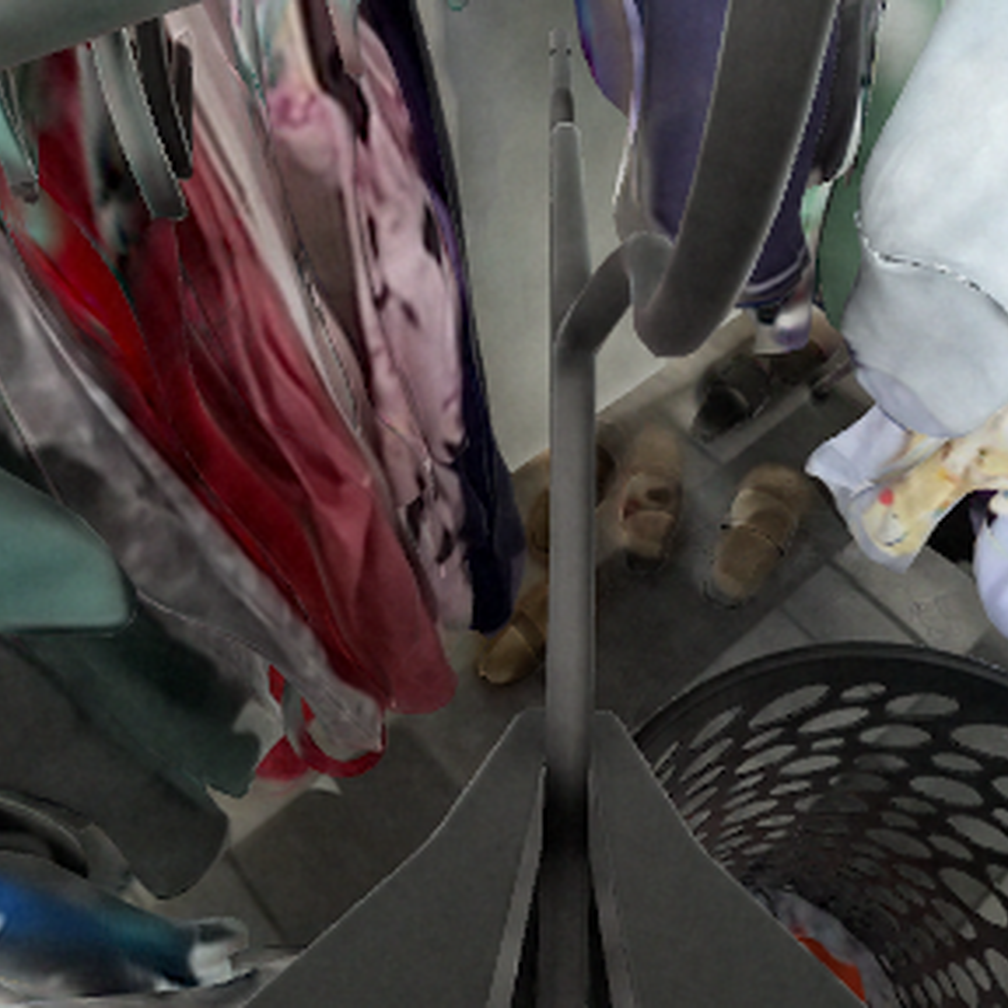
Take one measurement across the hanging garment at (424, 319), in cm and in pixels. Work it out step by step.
Actual size ≈ 4.7 cm
Endpoints: (385, 327), (471, 311)
Apparent size = sqrt((471 - 385)^2 + (327 - 311)^2) = 87 px
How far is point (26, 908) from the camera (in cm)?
35.9
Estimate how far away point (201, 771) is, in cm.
60.8
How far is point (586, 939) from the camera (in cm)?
9.4
